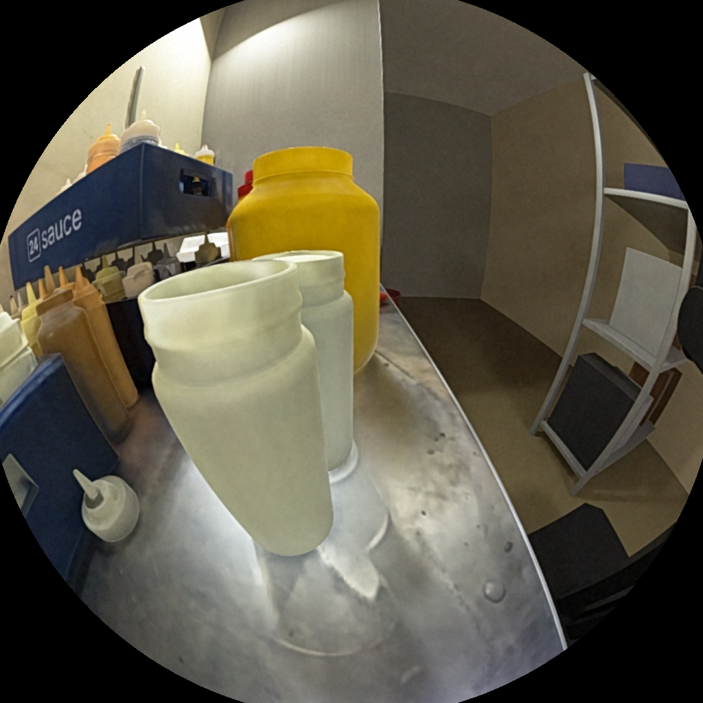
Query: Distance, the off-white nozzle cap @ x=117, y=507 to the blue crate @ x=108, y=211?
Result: 301 mm
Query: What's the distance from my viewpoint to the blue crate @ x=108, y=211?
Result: 161 mm
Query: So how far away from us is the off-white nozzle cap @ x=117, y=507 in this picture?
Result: 100 mm
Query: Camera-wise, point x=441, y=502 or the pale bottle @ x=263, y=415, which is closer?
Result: the pale bottle @ x=263, y=415
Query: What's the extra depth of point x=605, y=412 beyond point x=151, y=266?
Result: 386 mm
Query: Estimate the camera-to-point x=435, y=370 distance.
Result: 296 mm
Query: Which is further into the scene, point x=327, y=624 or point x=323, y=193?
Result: point x=323, y=193
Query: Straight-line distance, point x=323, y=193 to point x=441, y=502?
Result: 241 mm
